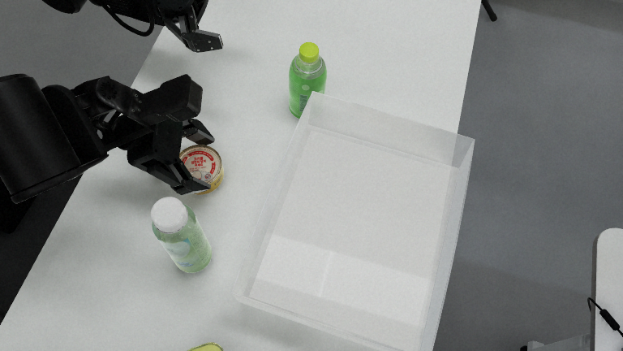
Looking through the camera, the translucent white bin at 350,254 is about 0.755 metres away.
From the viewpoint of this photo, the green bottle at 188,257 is 0.663 metres away.
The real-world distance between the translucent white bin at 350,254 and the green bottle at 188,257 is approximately 0.242 metres.
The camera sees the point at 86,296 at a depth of 0.715 metres.
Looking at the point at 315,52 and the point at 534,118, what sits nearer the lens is the point at 315,52.
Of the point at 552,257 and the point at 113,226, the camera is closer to the point at 113,226.
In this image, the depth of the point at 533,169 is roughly 1.726 metres.
